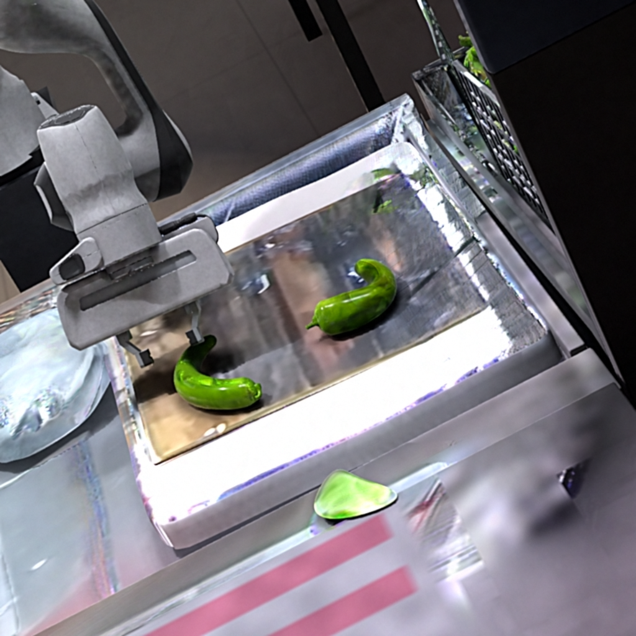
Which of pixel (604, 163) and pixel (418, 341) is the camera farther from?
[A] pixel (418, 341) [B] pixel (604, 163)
[A] pixel (418, 341)
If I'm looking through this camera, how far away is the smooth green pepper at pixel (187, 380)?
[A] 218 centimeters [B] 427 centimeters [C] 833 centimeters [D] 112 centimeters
[A] 218 centimeters
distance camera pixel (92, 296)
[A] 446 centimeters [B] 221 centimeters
[B] 221 centimeters
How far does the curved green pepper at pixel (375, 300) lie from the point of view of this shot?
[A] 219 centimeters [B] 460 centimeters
[A] 219 centimeters
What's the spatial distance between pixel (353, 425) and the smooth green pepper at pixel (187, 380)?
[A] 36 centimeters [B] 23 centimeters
[B] 23 centimeters
